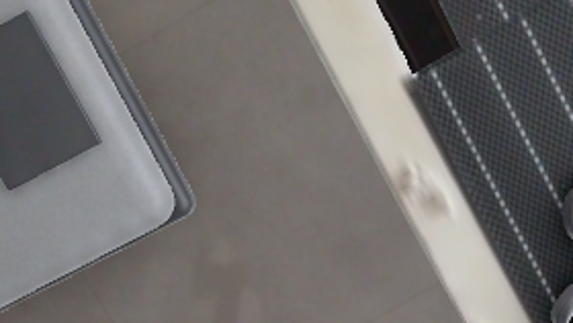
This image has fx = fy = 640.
Say whether the spot at pixel 481,7 is located less than 20 inches from the camera that shot this. Return a boolean.

True

Is the spot at pixel 160,317 nearer than 100 inches to the camera or not? Return a boolean.

True

If I'm looking through this camera, how far away is the spot at pixel 451,27?

10 inches.

